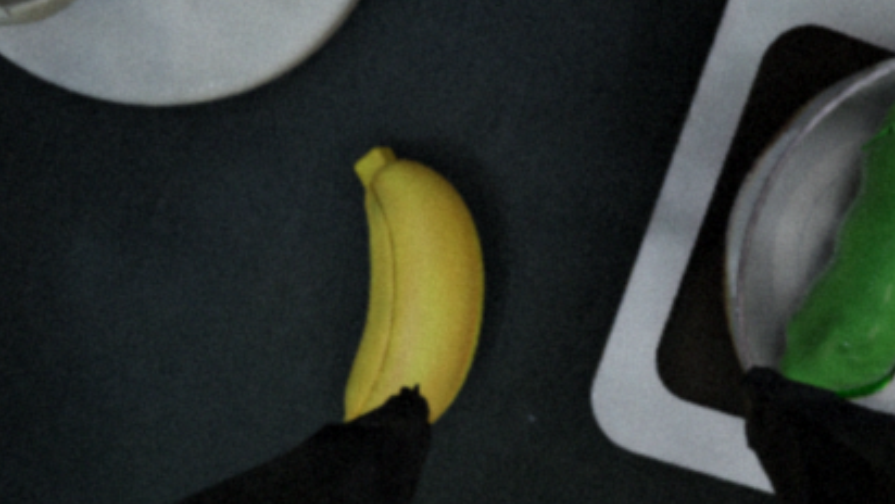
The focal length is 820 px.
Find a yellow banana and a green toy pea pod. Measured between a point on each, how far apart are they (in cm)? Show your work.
Yellow banana: pixel (409, 216), depth ≈ 23.0 cm
Green toy pea pod: pixel (887, 231), depth ≈ 20.0 cm
Offset across the image ≈ 12.3 cm
Depth offset = 23.0 − 20.0 = 3.0 cm
Straight-line distance = √(offset across the image² + depth offset²) = √(12.3² + 3.0²) = 12.7 cm
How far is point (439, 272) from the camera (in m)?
0.230
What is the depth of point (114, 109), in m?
0.249
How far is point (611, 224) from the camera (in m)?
0.264
